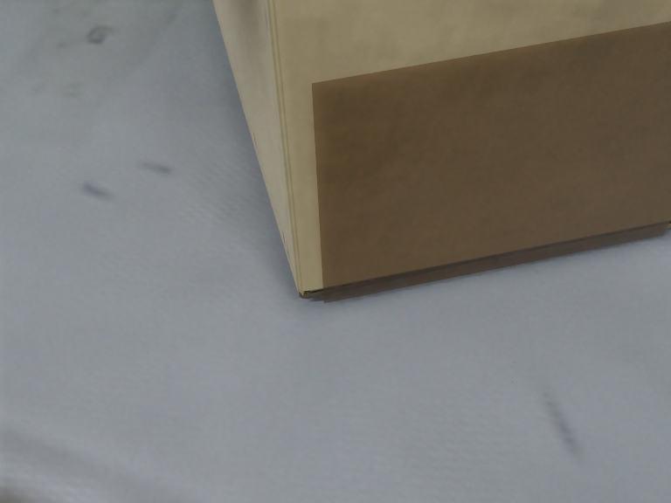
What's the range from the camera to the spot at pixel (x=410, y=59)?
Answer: 0.152 m
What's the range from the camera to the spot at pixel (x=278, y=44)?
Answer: 0.143 m
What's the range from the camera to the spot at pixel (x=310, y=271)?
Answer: 0.201 m
